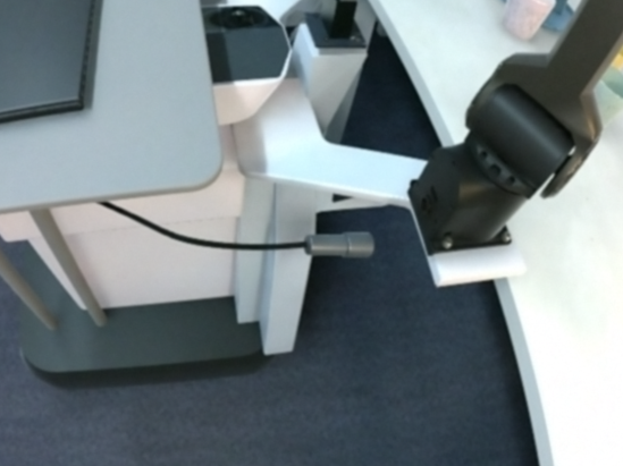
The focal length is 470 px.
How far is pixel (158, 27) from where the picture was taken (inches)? ~18.7 in
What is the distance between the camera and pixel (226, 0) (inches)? ~27.4 in
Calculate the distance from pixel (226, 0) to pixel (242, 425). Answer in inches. ~35.4 in
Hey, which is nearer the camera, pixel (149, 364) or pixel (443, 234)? pixel (443, 234)
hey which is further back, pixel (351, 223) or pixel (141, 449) pixel (351, 223)
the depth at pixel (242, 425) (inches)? ~41.0 in
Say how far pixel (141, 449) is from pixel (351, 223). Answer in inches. ~32.4 in
